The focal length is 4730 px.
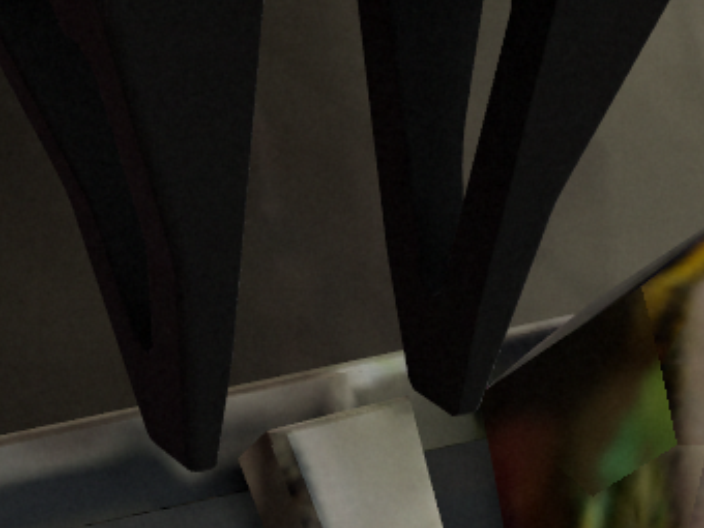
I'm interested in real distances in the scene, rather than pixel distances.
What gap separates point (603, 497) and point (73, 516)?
6.6cm

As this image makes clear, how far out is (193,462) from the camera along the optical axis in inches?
22.67

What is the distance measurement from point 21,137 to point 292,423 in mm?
1002

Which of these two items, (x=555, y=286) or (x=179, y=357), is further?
(x=555, y=286)

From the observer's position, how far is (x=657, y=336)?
59.1cm

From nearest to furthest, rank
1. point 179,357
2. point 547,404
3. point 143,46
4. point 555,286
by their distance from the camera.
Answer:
point 143,46 → point 179,357 → point 547,404 → point 555,286

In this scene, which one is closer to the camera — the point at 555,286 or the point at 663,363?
the point at 663,363

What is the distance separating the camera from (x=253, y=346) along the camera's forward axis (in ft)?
5.21

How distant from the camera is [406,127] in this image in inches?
23.56

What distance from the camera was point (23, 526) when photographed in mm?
586

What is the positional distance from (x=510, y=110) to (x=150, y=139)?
0.05 metres

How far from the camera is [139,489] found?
1.951 feet

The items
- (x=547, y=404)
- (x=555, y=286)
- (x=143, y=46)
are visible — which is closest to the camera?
(x=143, y=46)

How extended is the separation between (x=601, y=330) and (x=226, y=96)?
0.261ft

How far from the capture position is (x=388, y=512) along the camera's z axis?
0.59 m

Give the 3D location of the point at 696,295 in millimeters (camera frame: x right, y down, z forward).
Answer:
(43, 4, 591)

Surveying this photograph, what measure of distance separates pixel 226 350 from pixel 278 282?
41.01 inches

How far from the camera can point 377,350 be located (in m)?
1.61

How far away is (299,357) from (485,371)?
100.4 centimetres

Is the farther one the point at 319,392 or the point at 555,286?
the point at 555,286

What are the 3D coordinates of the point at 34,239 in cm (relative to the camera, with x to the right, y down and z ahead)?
(-10.6, -0.8, 158.1)

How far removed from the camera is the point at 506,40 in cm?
56.9

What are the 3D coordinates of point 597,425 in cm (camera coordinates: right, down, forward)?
(3.1, 2.0, 59.7)
